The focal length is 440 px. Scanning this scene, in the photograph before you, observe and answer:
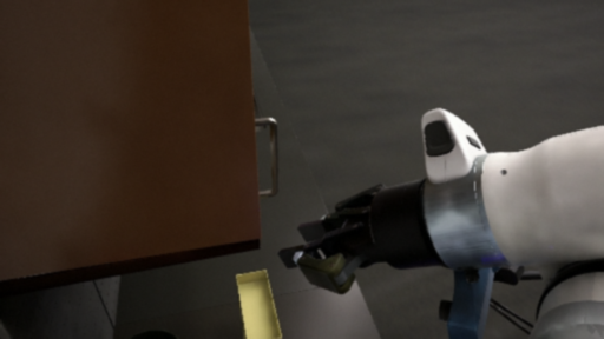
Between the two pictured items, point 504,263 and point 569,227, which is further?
point 504,263

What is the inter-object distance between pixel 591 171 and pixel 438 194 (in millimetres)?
100

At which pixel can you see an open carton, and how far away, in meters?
(261, 312), 0.858 meters

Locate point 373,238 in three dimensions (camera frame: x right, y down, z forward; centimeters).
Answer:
(6.1, 5.9, 37.2)

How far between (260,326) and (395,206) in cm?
56.5

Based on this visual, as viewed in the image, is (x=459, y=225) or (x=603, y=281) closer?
(x=603, y=281)

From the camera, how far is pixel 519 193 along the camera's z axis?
0.29 m

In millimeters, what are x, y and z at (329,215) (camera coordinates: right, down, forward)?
(30, 50, 467)

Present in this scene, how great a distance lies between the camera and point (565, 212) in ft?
0.89

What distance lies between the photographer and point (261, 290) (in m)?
0.90

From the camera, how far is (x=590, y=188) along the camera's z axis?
10.37 inches

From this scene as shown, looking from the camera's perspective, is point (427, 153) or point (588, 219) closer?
point (588, 219)

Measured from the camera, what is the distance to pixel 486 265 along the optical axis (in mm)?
328

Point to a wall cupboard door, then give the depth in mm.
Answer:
(271,193), 623 mm

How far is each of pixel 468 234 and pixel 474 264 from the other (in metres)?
0.03

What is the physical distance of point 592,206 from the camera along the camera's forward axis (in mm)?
263

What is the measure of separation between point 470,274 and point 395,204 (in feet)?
0.26

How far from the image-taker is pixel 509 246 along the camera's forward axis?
0.30 meters

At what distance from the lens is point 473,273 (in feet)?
1.12
